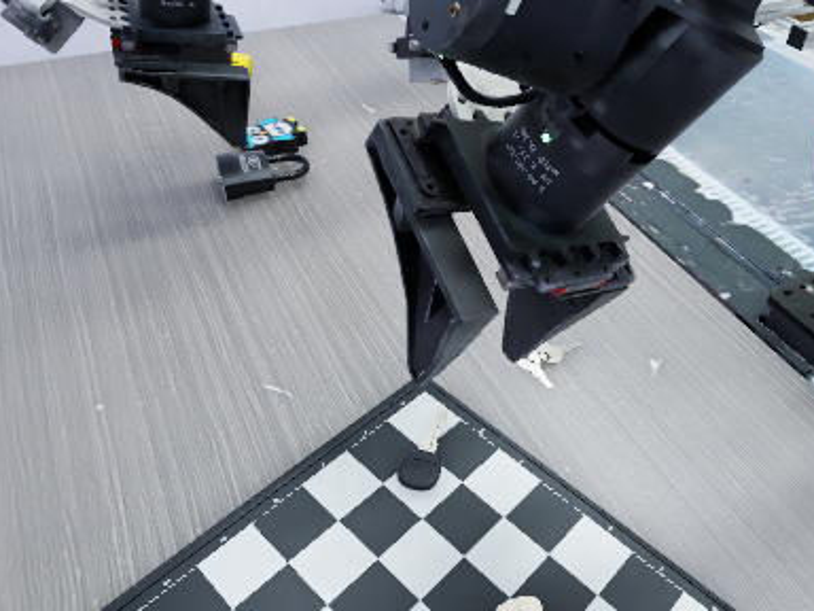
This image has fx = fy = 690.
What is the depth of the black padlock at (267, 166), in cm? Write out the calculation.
Real size: about 8.9 cm
Endpoints: (220, 178), (305, 157)
Size in the image = sqrt((305 - 220)^2 + (178 - 157)^2) = 88 px
Depth = focal length * real size / size in the image = 690 * 8.9 / 88 = 69.8 cm
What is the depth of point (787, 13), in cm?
114.2
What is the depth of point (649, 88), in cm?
24.2
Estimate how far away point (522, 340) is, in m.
0.38
